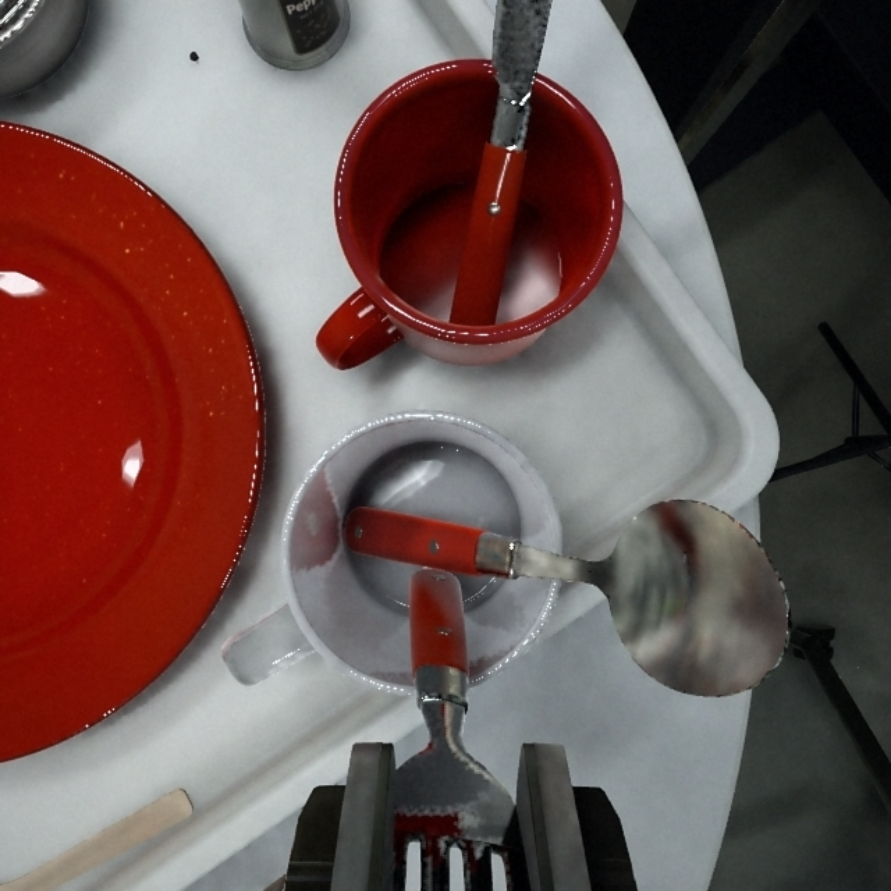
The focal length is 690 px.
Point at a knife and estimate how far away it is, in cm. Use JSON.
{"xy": [474, 301], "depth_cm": 26.6}
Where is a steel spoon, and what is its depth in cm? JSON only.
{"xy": [682, 596], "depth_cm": 16.1}
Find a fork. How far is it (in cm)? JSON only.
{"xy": [439, 774], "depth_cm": 12.5}
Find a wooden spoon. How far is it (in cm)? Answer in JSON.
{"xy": [173, 802], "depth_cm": 28.5}
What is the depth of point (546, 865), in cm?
9.3
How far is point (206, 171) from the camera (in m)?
0.30
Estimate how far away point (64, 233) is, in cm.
28.4
